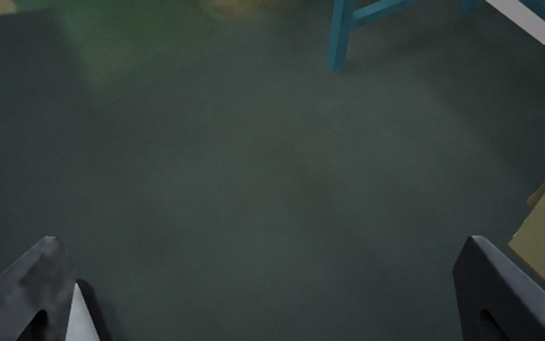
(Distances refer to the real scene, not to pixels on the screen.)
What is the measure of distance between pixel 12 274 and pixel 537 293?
0.315 ft

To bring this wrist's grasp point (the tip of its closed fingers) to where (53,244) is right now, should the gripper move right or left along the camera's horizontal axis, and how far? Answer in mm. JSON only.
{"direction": "left", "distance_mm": 45}

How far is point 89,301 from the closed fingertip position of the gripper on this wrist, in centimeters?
82.5

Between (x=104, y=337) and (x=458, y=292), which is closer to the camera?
(x=458, y=292)

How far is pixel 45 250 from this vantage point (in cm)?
9.3

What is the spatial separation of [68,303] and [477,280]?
90mm

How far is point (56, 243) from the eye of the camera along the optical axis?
3.87 inches

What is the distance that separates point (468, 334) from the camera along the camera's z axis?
99 millimetres

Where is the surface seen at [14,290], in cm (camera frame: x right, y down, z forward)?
(-4.7, 2.2, 8.2)

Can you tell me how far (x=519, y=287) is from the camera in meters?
0.082

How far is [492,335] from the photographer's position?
94 mm

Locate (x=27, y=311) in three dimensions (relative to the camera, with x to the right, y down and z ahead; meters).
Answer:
(-0.047, 0.027, 0.086)

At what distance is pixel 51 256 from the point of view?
96mm

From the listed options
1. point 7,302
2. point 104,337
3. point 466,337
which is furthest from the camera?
point 104,337

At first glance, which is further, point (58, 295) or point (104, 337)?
point (104, 337)

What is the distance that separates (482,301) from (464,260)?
1.1 centimetres

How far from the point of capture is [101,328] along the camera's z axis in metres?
0.803

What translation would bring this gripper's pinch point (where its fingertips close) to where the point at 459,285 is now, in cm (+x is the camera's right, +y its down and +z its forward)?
(4.5, 0.8, 0.0)

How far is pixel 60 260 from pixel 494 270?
0.090 meters

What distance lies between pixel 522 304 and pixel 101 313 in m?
0.866

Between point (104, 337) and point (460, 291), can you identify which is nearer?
point (460, 291)

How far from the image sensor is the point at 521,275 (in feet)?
0.280

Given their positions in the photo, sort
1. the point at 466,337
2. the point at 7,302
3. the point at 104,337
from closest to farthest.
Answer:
the point at 7,302 < the point at 466,337 < the point at 104,337

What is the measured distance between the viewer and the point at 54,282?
3.83 inches

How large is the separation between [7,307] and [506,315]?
0.295 feet

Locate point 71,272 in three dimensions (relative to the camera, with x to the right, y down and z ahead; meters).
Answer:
(-0.047, 0.024, 0.105)

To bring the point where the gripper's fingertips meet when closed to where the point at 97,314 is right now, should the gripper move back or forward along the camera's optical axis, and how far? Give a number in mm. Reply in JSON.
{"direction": "forward", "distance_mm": 713}
